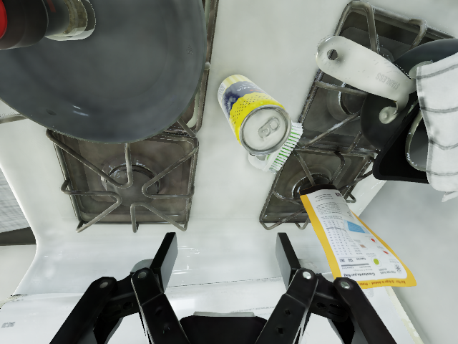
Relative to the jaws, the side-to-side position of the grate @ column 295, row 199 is 144 mm right.
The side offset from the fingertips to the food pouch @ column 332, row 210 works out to 191 mm right.
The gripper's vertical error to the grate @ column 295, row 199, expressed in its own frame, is 89 mm down.
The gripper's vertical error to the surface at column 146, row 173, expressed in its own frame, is 18 mm down.
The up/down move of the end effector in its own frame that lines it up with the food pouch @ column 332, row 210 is 80 mm down.
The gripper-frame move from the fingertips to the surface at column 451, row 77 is 217 mm right, 128 mm up and 69 mm forward.
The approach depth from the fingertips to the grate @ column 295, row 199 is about 238 mm.
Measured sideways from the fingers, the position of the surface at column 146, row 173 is 150 mm left.
